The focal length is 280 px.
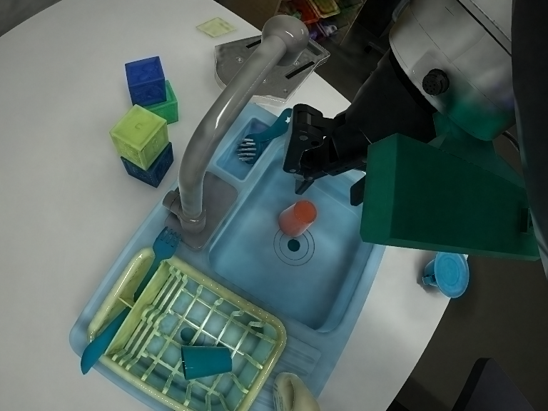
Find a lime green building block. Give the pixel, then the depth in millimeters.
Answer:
[141,147], 304 millimeters

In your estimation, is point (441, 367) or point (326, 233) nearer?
point (326, 233)

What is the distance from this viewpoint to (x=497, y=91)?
0.281 feet

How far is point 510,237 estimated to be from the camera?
4.14 inches

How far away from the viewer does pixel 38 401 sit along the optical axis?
0.773 ft

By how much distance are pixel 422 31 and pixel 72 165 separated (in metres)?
0.476

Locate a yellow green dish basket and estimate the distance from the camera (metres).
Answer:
[107, 312], 0.237 metres

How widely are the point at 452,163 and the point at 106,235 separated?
1.339 ft

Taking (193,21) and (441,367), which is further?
(441,367)

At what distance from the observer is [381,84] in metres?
0.140

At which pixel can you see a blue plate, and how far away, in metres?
[447, 272], 0.434 metres

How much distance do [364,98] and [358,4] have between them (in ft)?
5.436

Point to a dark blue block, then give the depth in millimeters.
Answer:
[161,163], 374 millimeters

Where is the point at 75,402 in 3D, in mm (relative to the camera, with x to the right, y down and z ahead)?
(-278, 276, 257)

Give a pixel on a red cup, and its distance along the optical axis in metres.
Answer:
[295, 222], 0.348 metres

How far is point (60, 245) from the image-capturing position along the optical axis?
0.328 meters

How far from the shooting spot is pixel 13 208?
1.042 ft

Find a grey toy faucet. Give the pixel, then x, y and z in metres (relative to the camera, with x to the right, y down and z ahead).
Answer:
(207, 203), at (-0.070, -0.002, 0.296)

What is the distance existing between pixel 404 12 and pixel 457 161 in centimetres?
8.2

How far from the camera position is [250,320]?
1.092 ft

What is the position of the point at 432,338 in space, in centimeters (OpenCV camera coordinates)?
(78.6, 65.9, 114.1)

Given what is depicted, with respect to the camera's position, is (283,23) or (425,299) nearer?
(283,23)

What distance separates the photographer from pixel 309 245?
1.282 feet
